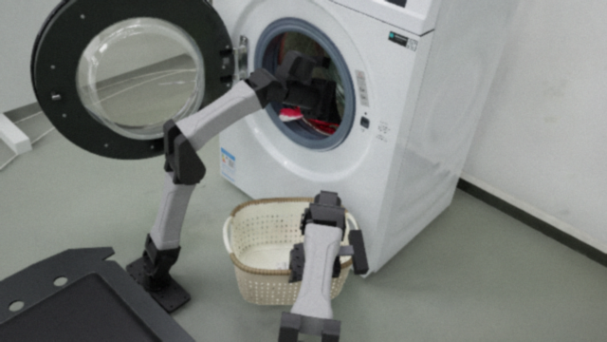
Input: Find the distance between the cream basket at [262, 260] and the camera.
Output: 1.31 metres
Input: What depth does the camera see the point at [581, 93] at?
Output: 1.39 metres
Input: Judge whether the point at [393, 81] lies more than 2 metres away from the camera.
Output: nope
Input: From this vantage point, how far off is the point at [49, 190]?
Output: 1.60 metres
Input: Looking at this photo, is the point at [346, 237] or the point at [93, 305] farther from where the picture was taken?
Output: the point at [346, 237]
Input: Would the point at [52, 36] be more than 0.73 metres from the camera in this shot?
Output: yep
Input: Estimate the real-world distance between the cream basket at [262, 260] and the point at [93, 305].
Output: 0.46 metres
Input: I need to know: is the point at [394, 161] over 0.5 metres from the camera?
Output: yep
